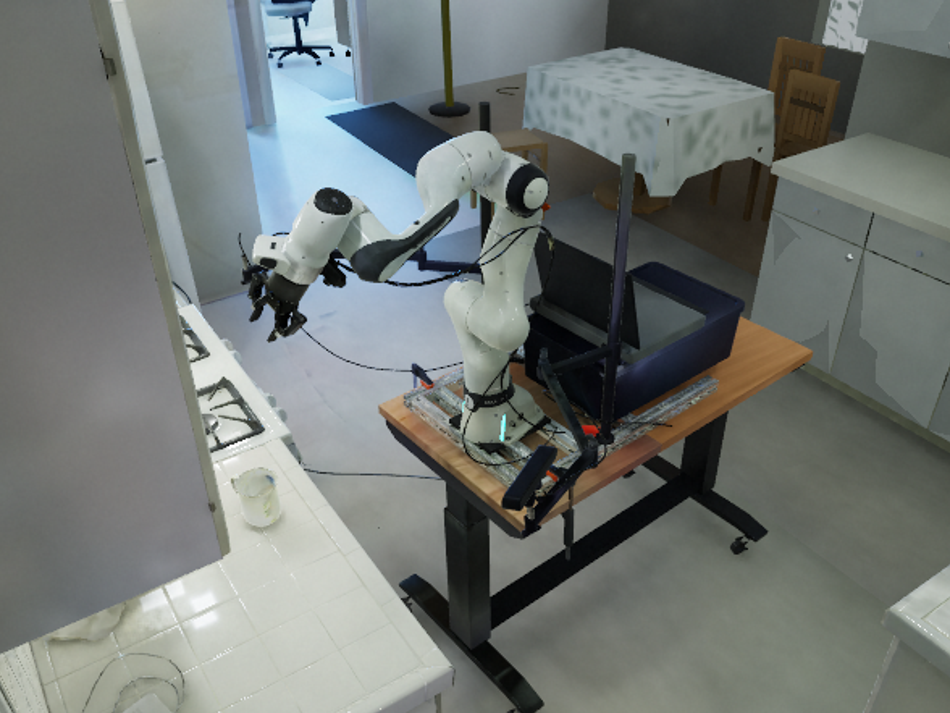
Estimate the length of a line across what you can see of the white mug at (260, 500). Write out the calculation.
Physical span: about 12.6 cm
Opposite edges: (250, 468), (269, 525)
Span in the image = sqrt((269 - 250)^2 + (525 - 468)^2) = 60 px
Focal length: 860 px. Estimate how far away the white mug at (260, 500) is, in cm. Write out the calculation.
Depth = focal length * physical span / span in the image = 860 * 12.6 / 60 = 180.6 cm
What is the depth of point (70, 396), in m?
0.922
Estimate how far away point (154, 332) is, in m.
0.940
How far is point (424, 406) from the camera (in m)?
2.290
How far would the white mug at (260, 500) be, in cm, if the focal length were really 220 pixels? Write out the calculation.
Depth = focal length * physical span / span in the image = 220 * 12.6 / 60 = 46.2 cm
